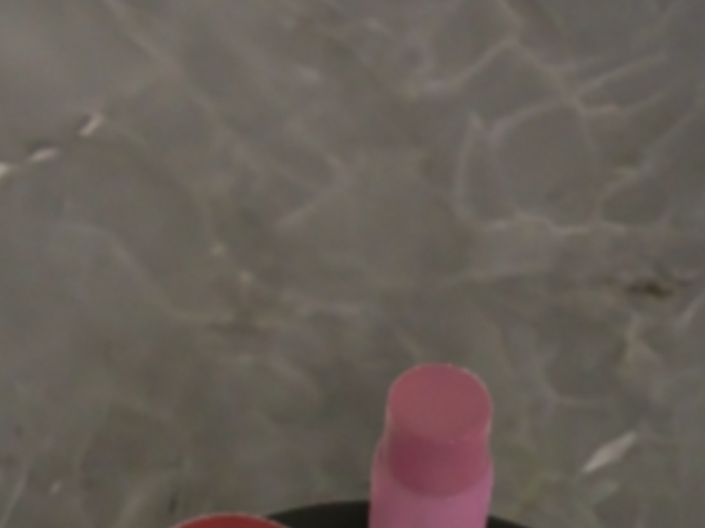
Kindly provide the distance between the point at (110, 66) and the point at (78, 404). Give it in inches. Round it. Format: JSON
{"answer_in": 3}
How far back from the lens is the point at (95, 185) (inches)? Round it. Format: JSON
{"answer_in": 10}
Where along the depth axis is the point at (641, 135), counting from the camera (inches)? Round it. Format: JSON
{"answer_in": 10}
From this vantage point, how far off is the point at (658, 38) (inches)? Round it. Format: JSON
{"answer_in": 10}
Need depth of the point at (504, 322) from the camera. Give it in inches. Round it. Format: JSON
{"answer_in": 10}
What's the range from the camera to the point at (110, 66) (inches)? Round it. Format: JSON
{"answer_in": 10}
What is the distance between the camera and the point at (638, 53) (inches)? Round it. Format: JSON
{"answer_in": 10}
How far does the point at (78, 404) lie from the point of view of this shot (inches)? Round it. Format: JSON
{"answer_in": 9}
